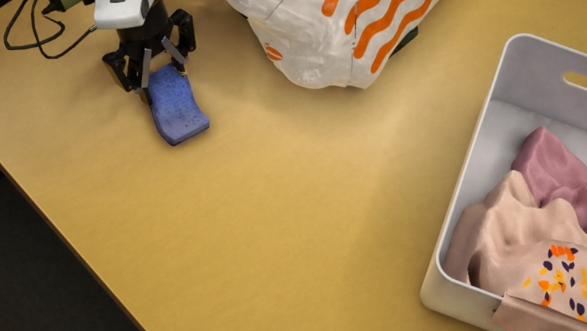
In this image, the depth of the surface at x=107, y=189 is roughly 178 cm.
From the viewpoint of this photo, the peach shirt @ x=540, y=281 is 158 cm away.
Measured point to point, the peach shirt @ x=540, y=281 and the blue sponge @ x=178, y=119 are 57 cm apart.
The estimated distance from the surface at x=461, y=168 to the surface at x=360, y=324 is 29 cm.
